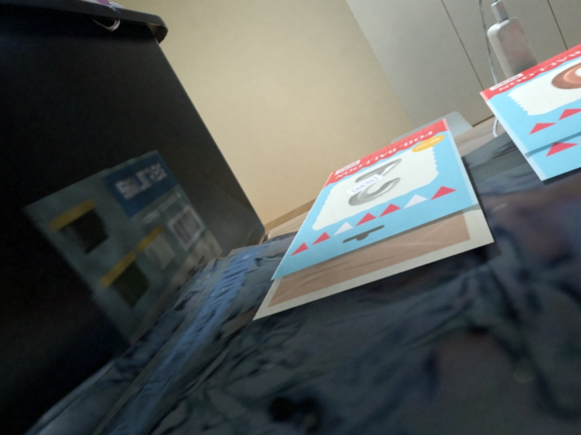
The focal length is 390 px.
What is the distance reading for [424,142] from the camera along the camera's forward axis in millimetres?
331

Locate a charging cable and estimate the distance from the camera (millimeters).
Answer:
[480, 4], 437 millimeters

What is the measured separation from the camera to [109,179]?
36.3cm

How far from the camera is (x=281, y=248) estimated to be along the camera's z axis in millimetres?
331

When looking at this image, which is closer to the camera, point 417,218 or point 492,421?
point 492,421

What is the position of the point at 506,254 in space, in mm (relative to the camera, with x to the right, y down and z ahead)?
(86, 15, 155)

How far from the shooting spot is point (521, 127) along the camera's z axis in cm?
24.2

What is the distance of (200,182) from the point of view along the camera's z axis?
50.6 centimetres

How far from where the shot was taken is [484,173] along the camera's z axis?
23.8 centimetres

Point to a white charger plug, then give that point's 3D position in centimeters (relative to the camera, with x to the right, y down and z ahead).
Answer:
(510,61), at (22.4, -15.9, 39.4)

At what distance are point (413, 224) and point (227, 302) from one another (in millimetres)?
146

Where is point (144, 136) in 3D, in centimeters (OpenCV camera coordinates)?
(-16.6, -9.2, 44.0)

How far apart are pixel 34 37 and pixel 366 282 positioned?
1.232 feet

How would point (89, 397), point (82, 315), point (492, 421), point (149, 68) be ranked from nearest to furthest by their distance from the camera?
point (492, 421) < point (89, 397) < point (82, 315) < point (149, 68)

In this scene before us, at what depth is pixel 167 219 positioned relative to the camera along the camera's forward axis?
0.413m

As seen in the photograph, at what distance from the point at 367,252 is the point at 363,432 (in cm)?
10.0

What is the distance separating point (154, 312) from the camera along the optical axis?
1.125 feet

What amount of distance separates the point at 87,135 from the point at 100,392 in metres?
0.240

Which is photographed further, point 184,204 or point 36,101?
point 184,204
